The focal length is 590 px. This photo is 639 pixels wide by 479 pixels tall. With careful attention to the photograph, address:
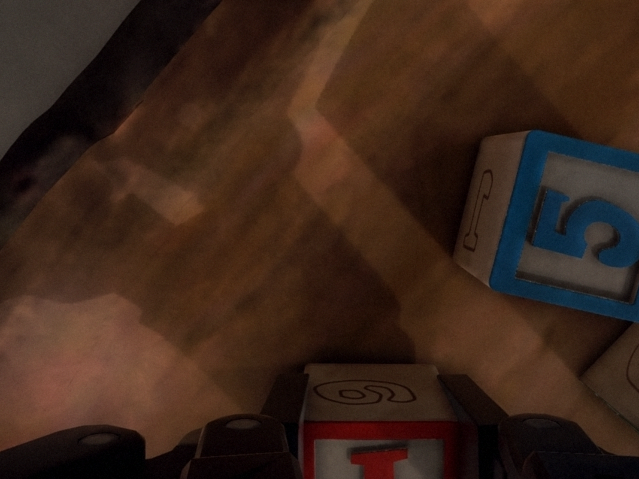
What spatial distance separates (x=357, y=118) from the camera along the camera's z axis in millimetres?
129

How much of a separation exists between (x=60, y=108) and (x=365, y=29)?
6.1 centimetres

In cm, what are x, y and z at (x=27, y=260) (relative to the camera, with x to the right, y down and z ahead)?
(-5.1, 0.4, 10.3)

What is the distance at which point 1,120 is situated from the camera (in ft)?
0.494

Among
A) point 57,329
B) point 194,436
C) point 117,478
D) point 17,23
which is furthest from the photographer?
point 17,23

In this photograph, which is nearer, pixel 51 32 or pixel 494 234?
pixel 494 234

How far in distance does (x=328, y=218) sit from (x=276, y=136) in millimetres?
22

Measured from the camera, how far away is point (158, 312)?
5.23 inches

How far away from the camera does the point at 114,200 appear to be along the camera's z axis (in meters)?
0.110

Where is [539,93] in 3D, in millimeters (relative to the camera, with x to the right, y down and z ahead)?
(49, -32, 129)

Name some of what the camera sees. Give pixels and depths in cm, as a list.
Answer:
- blue white cube (566, 205): 10.4 cm

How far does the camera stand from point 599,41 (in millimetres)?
128

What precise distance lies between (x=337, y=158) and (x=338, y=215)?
0.042ft

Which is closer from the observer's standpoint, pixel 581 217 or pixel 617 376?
pixel 581 217

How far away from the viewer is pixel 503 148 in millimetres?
113

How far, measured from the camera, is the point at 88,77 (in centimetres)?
9.8

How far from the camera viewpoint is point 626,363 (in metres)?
0.125

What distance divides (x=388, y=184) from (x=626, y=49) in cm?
6.0
